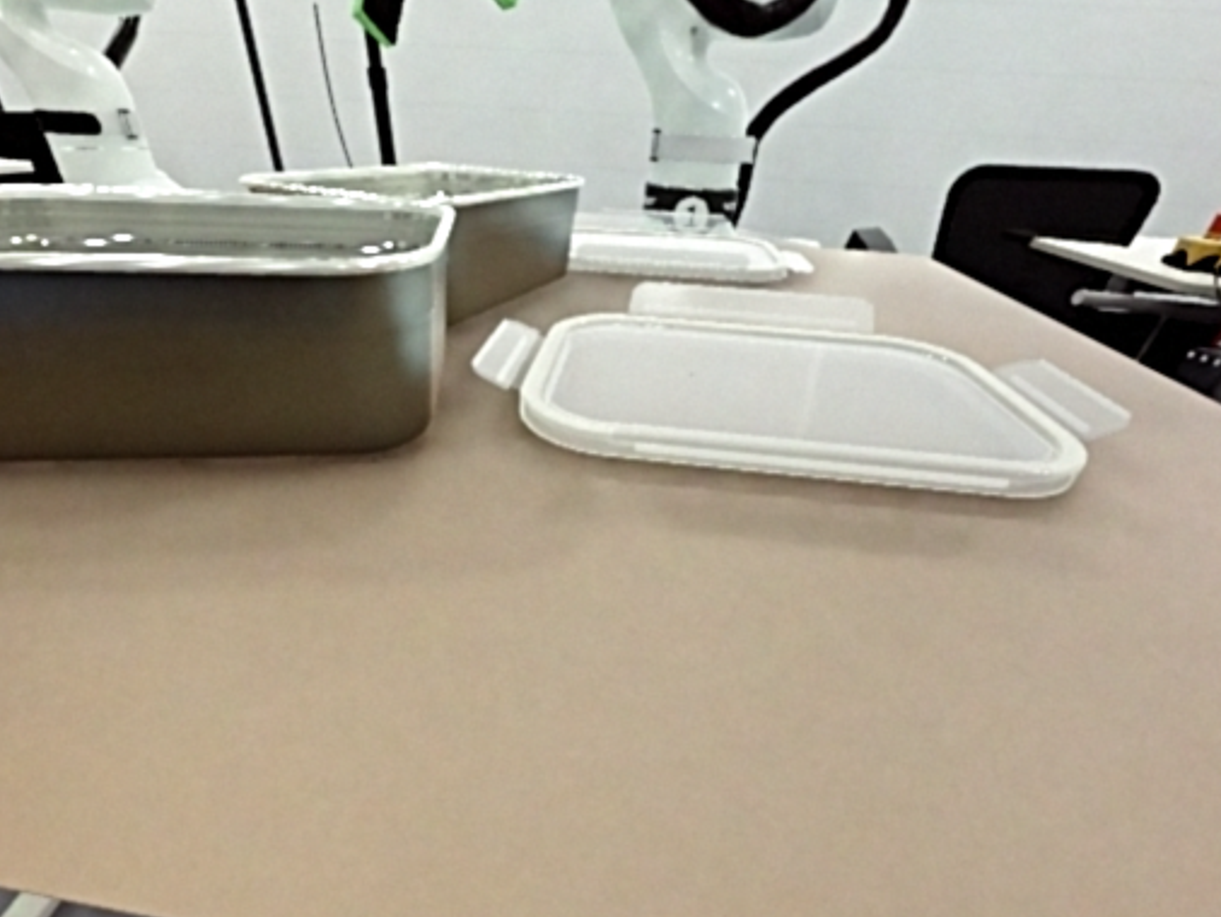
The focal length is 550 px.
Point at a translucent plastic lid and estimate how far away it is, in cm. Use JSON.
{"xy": [746, 360], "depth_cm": 23.9}
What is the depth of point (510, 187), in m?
0.389
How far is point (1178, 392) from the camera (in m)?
0.260
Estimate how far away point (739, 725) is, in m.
0.104
